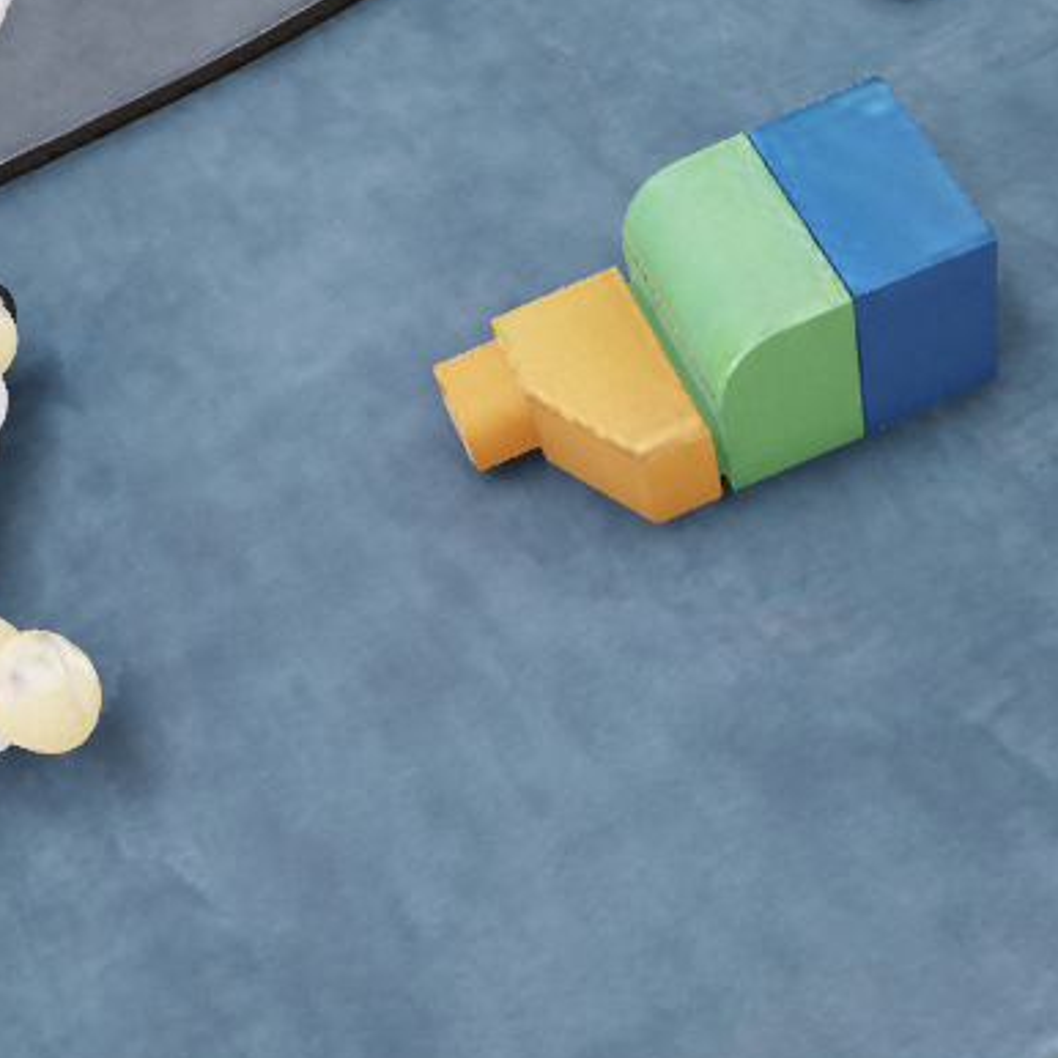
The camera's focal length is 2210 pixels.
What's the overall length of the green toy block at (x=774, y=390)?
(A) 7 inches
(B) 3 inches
B
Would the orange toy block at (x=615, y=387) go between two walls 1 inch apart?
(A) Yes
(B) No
B
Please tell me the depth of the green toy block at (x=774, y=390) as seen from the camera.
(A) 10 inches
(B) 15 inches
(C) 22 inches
C
